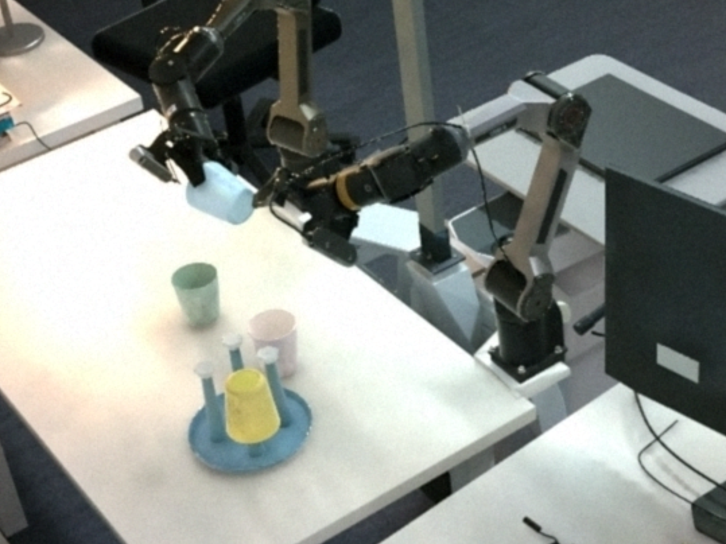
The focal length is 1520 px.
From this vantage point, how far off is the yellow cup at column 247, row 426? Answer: approximately 2.10 metres
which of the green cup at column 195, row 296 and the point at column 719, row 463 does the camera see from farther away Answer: the green cup at column 195, row 296
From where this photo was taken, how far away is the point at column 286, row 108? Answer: approximately 2.57 metres
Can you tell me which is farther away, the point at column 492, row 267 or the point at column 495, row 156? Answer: the point at column 495, row 156
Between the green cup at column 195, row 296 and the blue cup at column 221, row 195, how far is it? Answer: approximately 0.28 metres
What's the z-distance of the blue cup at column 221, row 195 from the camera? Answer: approximately 2.16 metres
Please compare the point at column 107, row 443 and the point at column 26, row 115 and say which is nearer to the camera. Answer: the point at column 107, row 443
